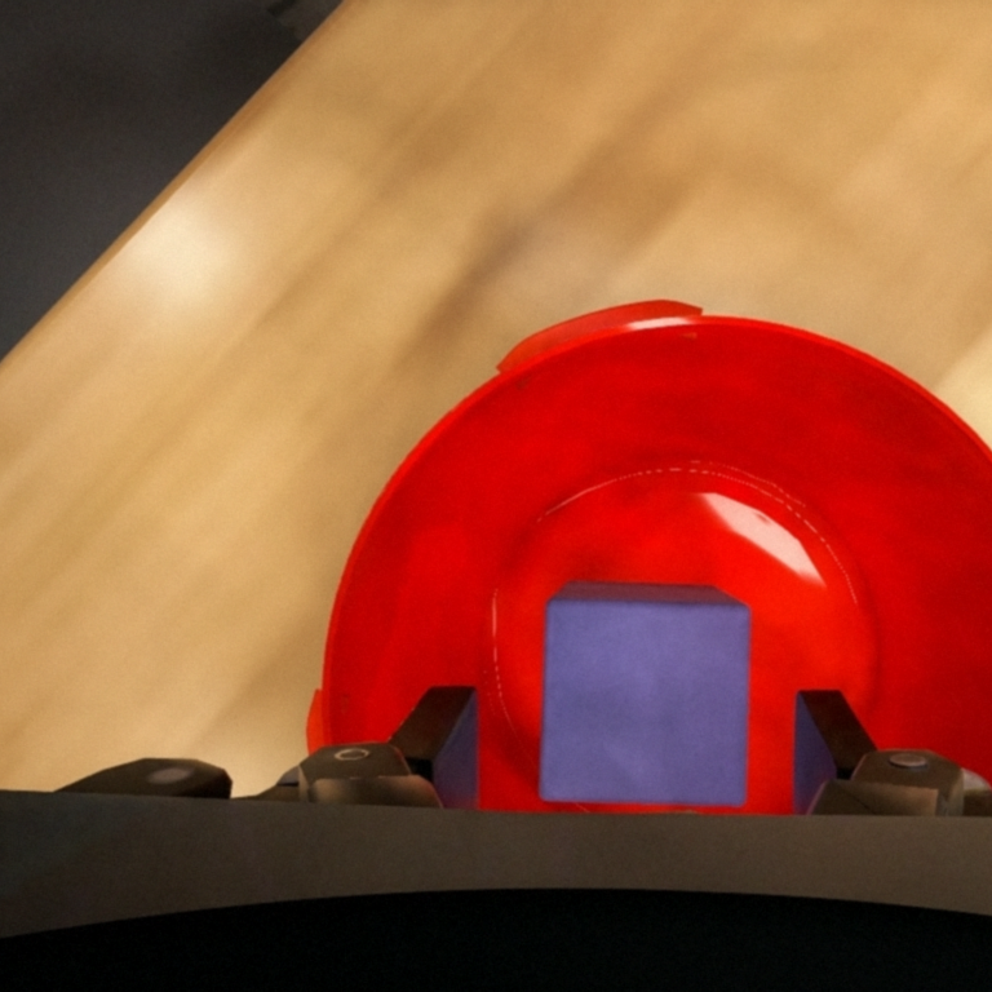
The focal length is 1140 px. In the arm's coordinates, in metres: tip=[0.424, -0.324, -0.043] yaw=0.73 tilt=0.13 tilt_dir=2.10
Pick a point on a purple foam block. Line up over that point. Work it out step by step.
Purple foam block: pixel (634, 654)
Where the gripper would land: (631, 720)
Error right in the picture ≈ 0.001 m
Error up in the picture ≈ 0.011 m
Picture right, in the arm's axes = (cos(yaw), sin(yaw)) = (cos(0.73), sin(0.73)) = (0.745, 0.667)
Picture up, in the arm's axes = (-sin(yaw), cos(yaw)) = (-0.667, 0.745)
Move = error right * picture right + error up * picture up = 0.001 * (0.745, 0.667) + 0.011 * (-0.667, 0.745) = (-0.007, 0.009) m
Target = tip + move = (0.424, -0.324) + (-0.007, 0.009) = (0.417, -0.315) m
Length of the move = sqrt((-0.007)^2 + 0.009^2) = 0.011 m
Lined up before the move (within 0.02 m)? 0.011 < 0.02, so yes
